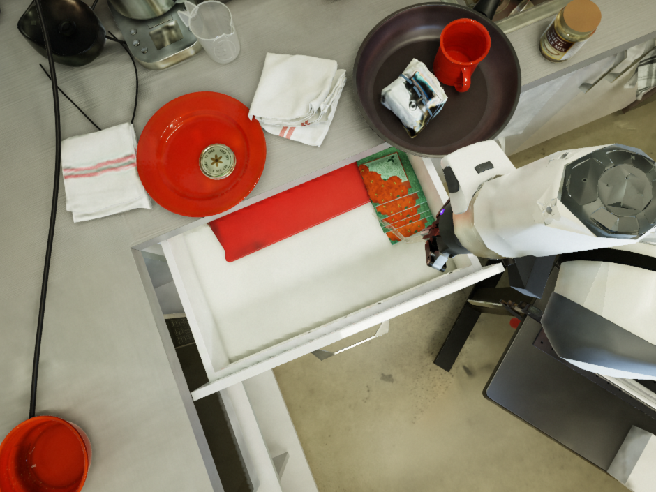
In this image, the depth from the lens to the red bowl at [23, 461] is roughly 27.0 inches.
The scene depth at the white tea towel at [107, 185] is 29.5 inches.
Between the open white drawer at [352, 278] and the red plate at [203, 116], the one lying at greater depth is the open white drawer.
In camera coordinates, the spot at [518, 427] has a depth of 60.0 inches.
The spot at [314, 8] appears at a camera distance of 31.6 inches.
